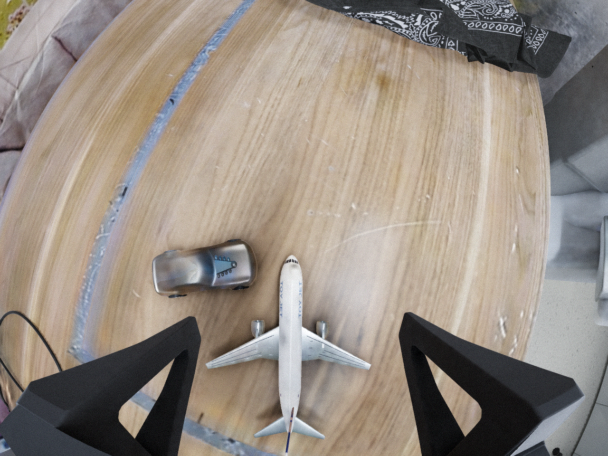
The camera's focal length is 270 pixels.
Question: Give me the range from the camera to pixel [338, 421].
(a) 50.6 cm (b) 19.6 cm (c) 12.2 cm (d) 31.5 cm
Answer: b

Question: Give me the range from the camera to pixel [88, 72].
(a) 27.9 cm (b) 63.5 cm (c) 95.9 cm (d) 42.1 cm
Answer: a

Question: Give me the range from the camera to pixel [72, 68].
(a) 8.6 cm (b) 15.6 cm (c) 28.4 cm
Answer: c

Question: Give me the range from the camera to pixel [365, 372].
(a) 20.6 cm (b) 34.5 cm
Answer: a

